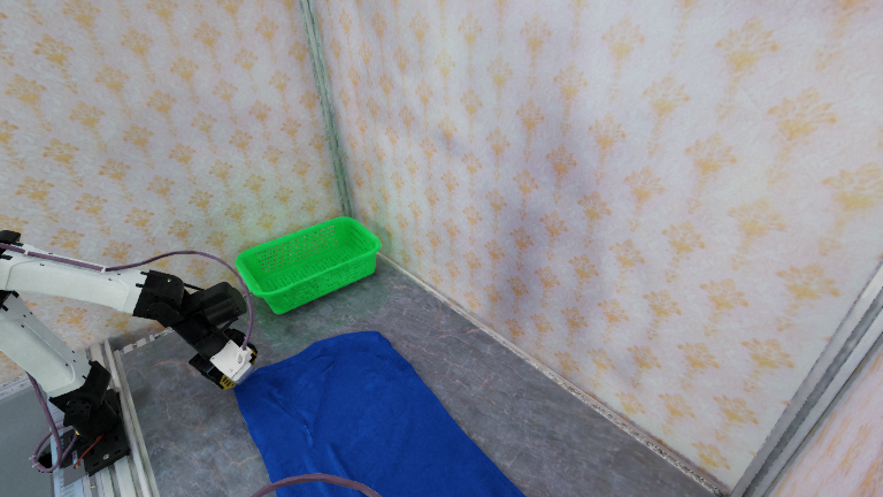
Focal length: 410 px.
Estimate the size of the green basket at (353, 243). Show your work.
True size ≈ 37.0 cm
Edge pixels: (249, 288), (372, 233)
Apparent size = sqrt((372 - 249)^2 + (288 - 233)^2) = 135 px
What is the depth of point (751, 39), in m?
0.447
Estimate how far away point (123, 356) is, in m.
1.015
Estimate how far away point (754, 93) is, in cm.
46.3
